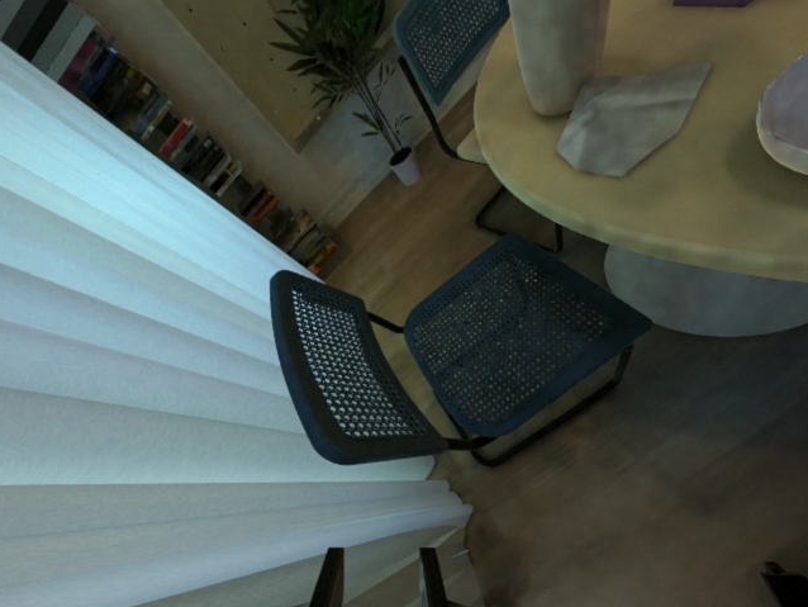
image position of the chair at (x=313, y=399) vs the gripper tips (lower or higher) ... Higher.
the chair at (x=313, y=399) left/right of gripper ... Left.
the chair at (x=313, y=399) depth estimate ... 15.8 in.
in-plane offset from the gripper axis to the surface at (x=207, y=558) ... 7.8 in to the left, 5.0 in down.
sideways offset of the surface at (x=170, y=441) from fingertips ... 11.9 in to the left.
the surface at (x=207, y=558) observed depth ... 12.2 in.
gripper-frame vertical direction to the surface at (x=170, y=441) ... Down.
